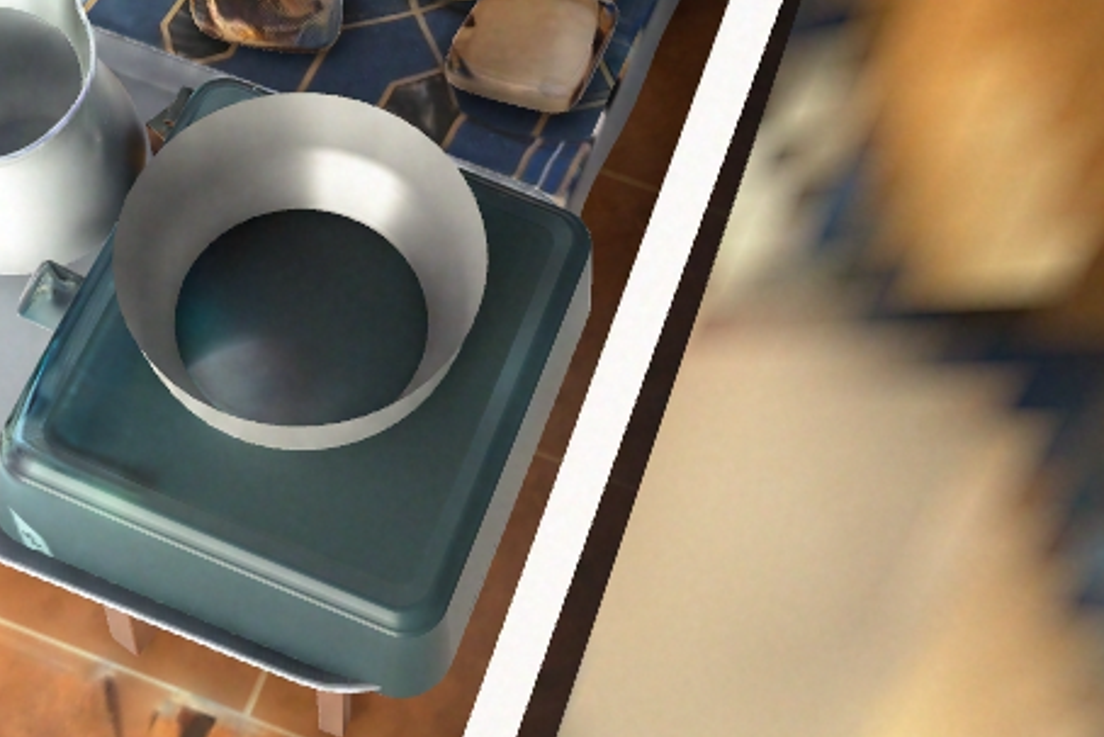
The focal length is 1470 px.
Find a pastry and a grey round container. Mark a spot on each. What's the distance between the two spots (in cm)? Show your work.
Pastry: at (550, 32), depth ≈ 117.2 cm
Grey round container: at (261, 134), depth ≈ 89.0 cm
Difference in the image plane ≈ 22.1 cm
Depth difference = 117.2 - 89.0 = 28.2 cm
Total distance = √(difference in the image plane² + depth difference²) = √(22.1² + 28.2²) = 35.8 cm
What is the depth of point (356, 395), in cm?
88.5
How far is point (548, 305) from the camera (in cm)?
92.4
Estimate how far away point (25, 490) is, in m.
0.857
